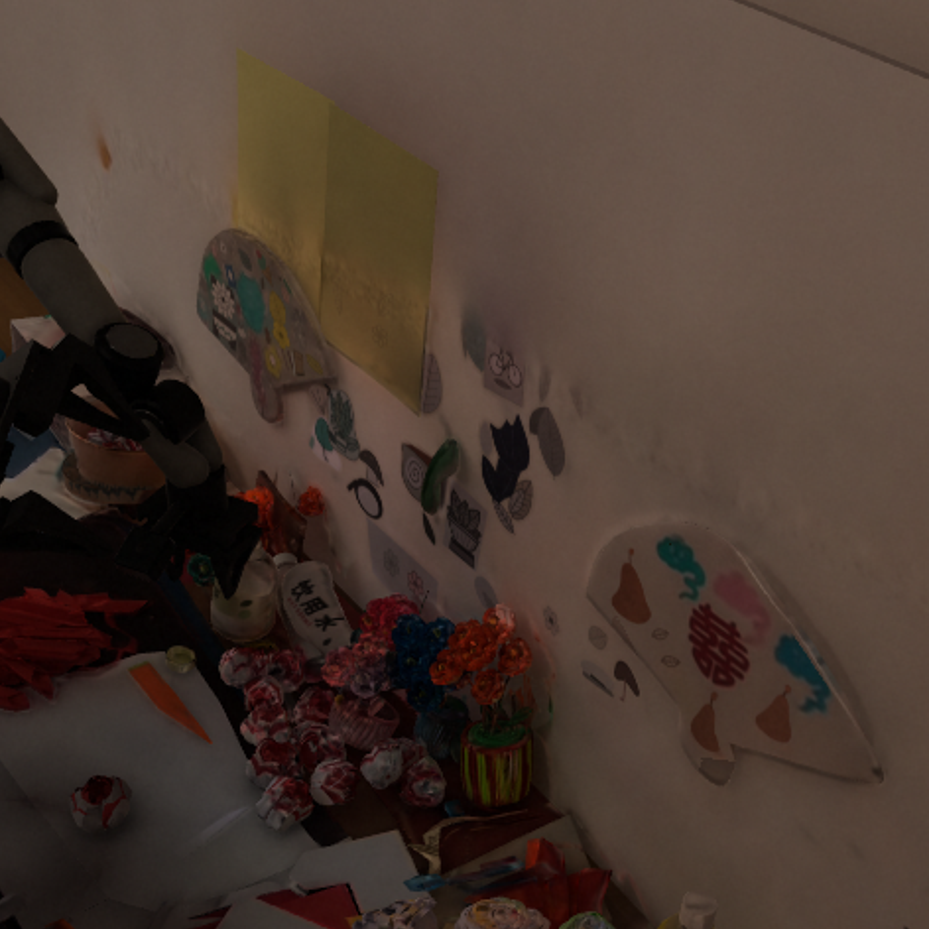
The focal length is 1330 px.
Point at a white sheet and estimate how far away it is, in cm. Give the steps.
Pixel: (219, 841)
Edges: (61, 836), (228, 721)
Apparent span = √((228 − 61)² + (836 − 721)²) = 203 px
Real span ≈ 20.3 cm
Depth = focal length × real span / apparent span = 1330 × 20.3 / 203 = 133.0 cm
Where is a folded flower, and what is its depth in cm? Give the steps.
Pixel: (290, 809)
Edges: (263, 820), (306, 784)
Apparent span = √((306 − 263)² + (820 − 784)²) = 56 px
Real span ≈ 5.2 cm
Depth = focal length × real span / apparent span = 1330 × 5.2 / 56 = 123.5 cm
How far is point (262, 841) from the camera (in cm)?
127.9
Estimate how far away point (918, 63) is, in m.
0.828
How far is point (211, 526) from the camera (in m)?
1.303
